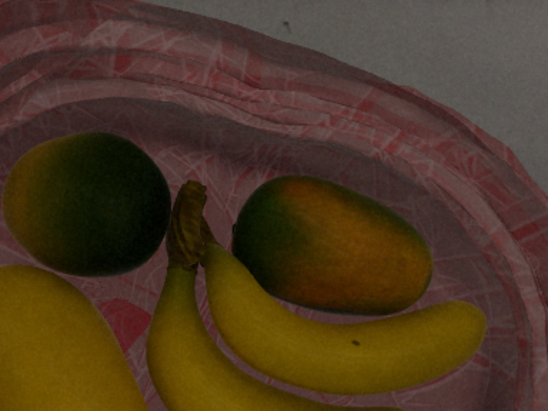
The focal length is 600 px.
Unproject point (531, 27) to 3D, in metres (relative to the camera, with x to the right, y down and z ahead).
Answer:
(0.204, -0.141, 0.481)

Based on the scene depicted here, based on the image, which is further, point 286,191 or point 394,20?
point 394,20

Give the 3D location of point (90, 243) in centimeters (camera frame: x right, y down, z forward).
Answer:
(-8.5, 1.8, 27.5)

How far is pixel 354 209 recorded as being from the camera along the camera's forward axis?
1.009 ft

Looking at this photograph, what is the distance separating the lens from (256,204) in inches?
12.01

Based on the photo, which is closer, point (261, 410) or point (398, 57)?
point (261, 410)

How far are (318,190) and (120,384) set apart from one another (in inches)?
5.22

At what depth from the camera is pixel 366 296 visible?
12.05 inches

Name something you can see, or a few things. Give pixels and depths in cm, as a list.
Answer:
- bananas (437, 334): 30.5 cm
- green mango (114, 196): 27.7 cm

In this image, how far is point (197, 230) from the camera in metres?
0.32

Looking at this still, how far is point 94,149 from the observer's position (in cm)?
28.7

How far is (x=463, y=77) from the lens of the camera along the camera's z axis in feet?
1.47

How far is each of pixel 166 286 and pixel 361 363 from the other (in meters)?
0.11

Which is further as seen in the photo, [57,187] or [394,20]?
[394,20]

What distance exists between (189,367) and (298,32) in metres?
0.26

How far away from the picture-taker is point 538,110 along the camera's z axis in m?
0.45

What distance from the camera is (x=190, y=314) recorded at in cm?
30.4

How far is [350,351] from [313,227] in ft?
0.20
